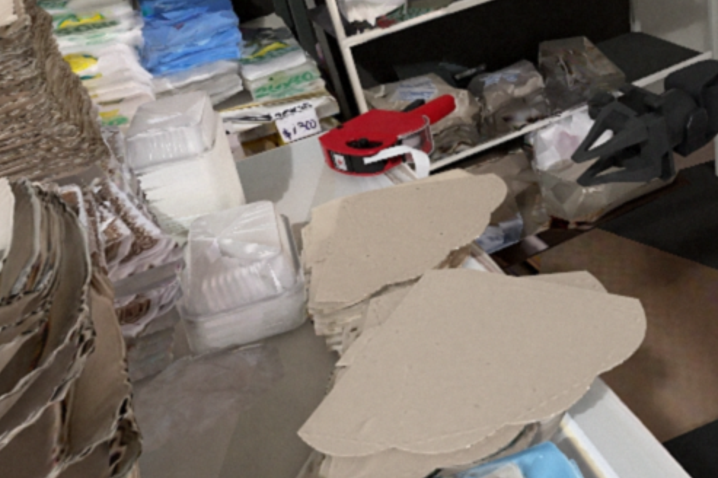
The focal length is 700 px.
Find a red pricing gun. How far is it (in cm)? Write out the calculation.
Location: (353, 133)
Edges: (324, 160), (446, 116)
Span in the image = sqrt((446 - 324)**2 + (160 - 116)**2) = 130 px
Physical span ~ 21.8 cm
Depth = focal length * physical span / span in the image = 700 * 21.8 / 130 = 117.4 cm
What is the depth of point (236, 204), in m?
0.957
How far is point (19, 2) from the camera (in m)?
0.805
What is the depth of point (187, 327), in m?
0.762
